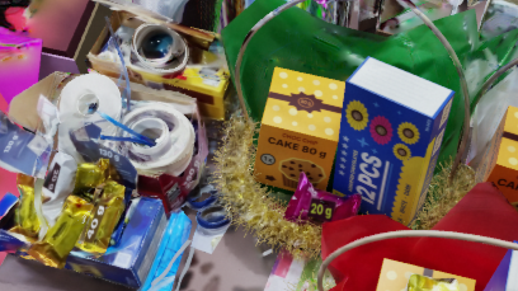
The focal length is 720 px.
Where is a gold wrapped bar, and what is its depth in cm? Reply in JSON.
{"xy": [60, 248], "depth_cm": 82.8}
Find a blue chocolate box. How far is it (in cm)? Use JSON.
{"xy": [400, 136], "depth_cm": 70.8}
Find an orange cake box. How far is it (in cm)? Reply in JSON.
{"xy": [290, 104], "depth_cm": 79.0}
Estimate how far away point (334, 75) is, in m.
0.864
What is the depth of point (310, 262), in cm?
86.6
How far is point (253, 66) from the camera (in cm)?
87.8
